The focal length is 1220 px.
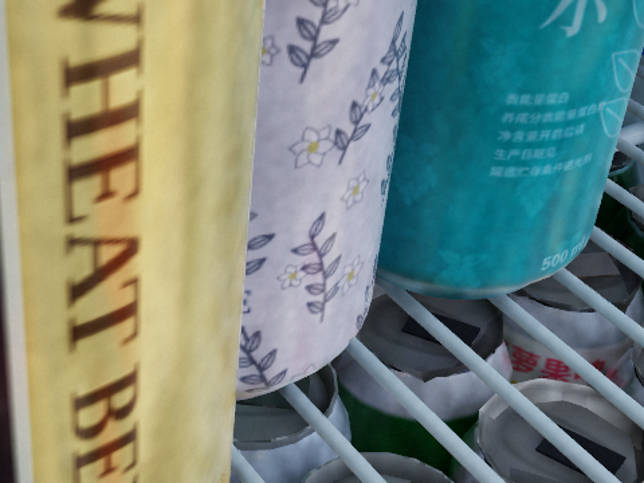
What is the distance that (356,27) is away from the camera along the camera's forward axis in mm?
187

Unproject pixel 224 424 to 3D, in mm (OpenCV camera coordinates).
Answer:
(-11, 20, 133)

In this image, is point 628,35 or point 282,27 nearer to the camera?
point 282,27

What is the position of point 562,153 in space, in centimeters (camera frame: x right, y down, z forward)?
(4.7, -1.7, 23.9)

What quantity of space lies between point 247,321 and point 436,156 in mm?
53

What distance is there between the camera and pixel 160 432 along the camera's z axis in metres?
0.12

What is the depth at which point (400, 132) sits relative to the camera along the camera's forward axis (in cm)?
23.8

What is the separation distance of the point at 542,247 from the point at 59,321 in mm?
168

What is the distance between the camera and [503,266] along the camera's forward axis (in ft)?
0.83

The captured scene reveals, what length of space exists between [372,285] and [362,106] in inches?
1.94

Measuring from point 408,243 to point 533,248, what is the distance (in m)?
0.03

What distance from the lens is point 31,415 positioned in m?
0.10

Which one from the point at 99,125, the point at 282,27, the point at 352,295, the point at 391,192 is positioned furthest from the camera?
the point at 391,192

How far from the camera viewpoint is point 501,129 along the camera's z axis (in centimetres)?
23.2

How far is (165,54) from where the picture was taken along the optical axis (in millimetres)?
93

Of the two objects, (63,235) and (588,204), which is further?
(588,204)

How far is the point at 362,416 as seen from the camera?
0.41 metres

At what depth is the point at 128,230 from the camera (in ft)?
0.32

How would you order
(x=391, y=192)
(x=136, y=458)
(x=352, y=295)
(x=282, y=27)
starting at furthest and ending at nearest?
(x=391, y=192) → (x=352, y=295) → (x=282, y=27) → (x=136, y=458)

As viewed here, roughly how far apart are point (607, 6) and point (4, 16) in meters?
0.16

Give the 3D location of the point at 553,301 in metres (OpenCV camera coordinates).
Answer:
(0.083, 0.022, 0.440)
